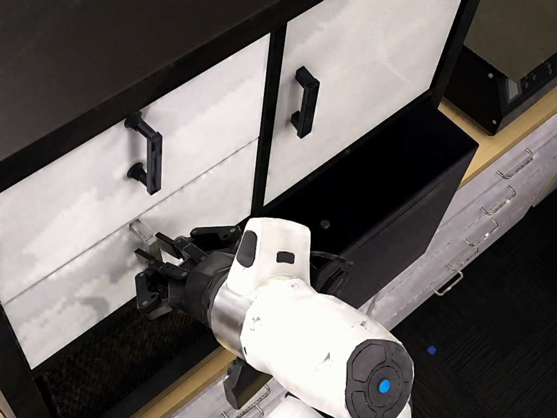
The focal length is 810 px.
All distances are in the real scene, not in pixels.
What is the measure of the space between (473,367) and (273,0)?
1.788m

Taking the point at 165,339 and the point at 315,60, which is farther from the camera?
the point at 165,339

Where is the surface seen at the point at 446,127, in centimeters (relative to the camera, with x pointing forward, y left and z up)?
(122.1, -25.3, 12.2)

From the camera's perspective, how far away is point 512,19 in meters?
1.614

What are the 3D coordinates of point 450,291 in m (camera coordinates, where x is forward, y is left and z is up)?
(2.441, -0.516, -0.248)

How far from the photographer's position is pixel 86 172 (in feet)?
2.370

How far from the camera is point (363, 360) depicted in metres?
0.615

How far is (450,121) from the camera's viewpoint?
3.966 feet

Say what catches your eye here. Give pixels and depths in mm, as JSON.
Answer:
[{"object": "counter drawer", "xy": [480, 223], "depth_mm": 1998}]

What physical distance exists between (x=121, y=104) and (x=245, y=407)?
1.119 metres

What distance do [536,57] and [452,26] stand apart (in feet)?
1.722

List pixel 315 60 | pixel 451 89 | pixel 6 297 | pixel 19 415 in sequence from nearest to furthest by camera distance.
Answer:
pixel 6 297
pixel 315 60
pixel 19 415
pixel 451 89

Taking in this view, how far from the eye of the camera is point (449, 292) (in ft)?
7.999

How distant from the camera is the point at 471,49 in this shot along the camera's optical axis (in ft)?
5.119

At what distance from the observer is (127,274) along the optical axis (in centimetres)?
92.0

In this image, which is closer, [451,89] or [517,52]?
[517,52]

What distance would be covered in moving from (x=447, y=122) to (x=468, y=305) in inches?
51.72

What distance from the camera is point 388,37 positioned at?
38.27 inches
